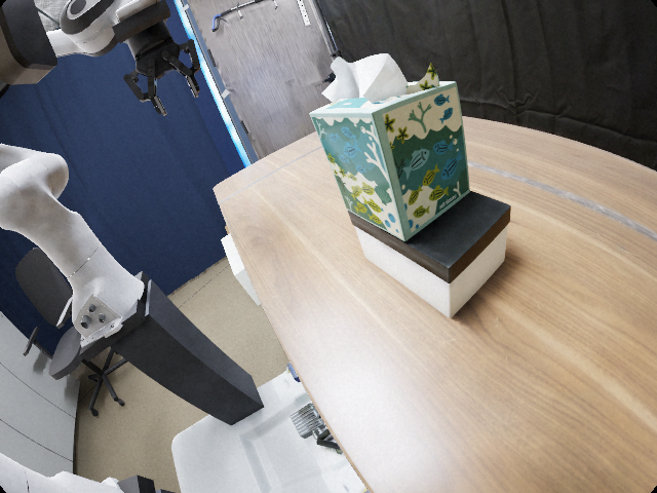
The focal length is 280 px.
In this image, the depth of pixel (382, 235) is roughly 30 centimeters.
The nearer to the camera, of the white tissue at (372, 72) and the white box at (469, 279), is the white tissue.
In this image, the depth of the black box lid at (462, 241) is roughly 24 centimeters.
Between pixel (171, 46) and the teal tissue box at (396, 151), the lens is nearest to the teal tissue box at (396, 151).
